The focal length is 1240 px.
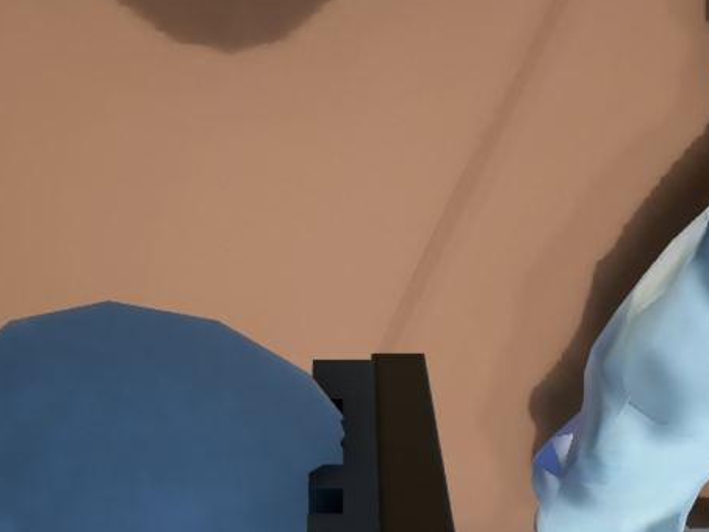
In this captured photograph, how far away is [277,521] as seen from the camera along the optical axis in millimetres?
73

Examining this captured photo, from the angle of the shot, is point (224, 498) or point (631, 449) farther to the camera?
point (631, 449)

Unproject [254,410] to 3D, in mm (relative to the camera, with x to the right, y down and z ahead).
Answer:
(-6, 8, 68)

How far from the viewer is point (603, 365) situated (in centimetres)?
16.5

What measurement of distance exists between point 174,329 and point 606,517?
0.13m

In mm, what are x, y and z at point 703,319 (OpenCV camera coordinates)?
(41, 6, 148)

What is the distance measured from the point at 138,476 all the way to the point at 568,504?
12.9 cm

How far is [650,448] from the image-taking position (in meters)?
0.16

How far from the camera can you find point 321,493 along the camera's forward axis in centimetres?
7.1

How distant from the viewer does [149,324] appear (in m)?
0.07

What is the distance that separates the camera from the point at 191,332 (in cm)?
6.7

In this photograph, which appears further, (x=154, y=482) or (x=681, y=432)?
(x=681, y=432)

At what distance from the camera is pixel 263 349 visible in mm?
71

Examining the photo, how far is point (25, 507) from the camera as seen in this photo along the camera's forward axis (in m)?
0.07

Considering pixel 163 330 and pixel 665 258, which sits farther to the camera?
pixel 665 258

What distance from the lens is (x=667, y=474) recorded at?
17.0 centimetres

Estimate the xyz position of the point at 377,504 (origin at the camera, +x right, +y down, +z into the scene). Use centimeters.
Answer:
(0.1, 1.3, 7.0)
